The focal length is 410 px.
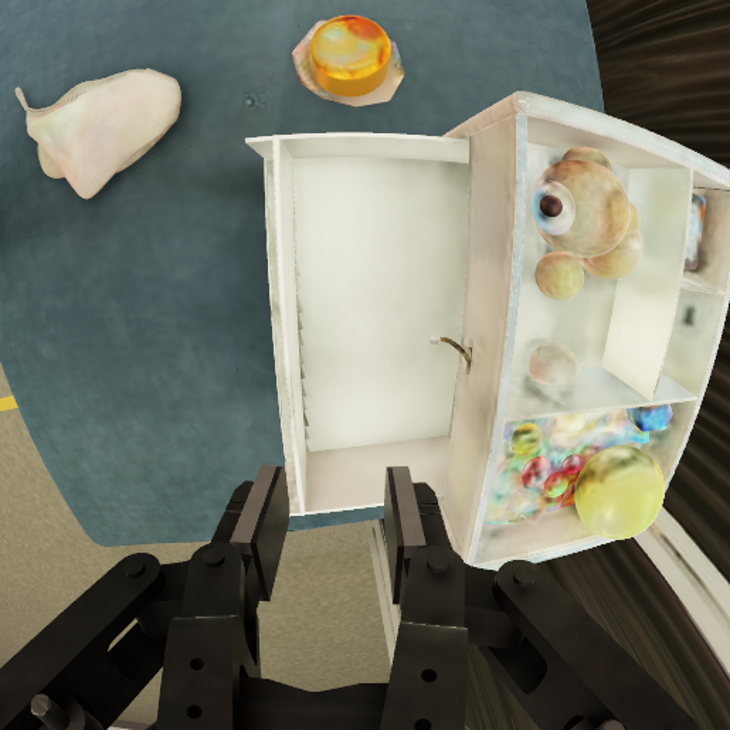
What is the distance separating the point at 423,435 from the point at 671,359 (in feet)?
0.556

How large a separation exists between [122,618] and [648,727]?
0.100 metres

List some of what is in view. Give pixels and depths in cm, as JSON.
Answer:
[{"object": "orange jelly", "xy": [345, 70], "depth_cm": 26.9}, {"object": "brown toy bear", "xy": [611, 241], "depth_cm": 13.1}, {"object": "yellow ball", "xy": [625, 481], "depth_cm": 15.4}, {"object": "pale cloth", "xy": [126, 114], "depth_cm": 26.0}]

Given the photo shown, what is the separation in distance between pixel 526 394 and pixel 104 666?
17.3 centimetres

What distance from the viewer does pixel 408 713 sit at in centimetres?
4.2

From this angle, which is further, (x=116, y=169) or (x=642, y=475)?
(x=116, y=169)

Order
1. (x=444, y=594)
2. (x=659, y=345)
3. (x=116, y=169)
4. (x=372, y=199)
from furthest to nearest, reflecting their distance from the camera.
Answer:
1. (x=116, y=169)
2. (x=372, y=199)
3. (x=659, y=345)
4. (x=444, y=594)

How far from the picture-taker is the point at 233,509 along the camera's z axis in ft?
0.335

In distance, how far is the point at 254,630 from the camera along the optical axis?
0.260ft

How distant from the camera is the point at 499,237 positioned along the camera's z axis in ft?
0.439

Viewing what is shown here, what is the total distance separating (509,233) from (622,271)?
0.229 feet

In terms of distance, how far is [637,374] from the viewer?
165mm

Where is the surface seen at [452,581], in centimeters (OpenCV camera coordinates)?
(1.8, 4.4, 7.3)

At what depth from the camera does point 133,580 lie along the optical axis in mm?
69

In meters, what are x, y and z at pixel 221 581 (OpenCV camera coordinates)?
(-0.030, 0.044, 0.072)

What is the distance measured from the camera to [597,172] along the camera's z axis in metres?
0.123

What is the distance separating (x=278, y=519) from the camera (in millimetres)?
109

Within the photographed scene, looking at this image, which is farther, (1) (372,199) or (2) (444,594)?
(1) (372,199)
